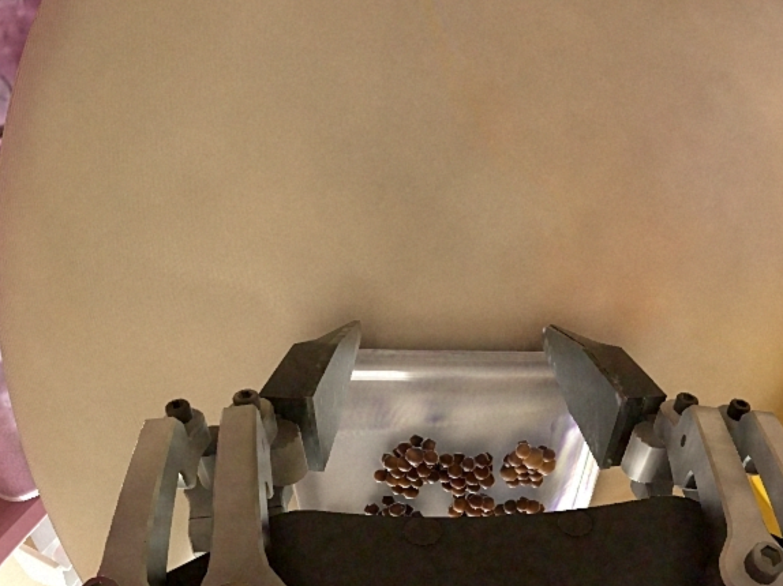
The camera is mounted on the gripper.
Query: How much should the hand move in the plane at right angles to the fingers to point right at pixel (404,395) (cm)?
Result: left by 1.8cm, then down by 3.1cm
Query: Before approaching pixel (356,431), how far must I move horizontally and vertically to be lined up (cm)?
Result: left by 3.9cm, then down by 4.9cm
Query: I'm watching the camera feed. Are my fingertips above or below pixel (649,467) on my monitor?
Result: above
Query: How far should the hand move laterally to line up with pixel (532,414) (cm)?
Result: right by 3.5cm
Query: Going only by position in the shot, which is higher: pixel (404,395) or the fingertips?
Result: the fingertips
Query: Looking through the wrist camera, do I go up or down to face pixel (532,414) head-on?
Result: down
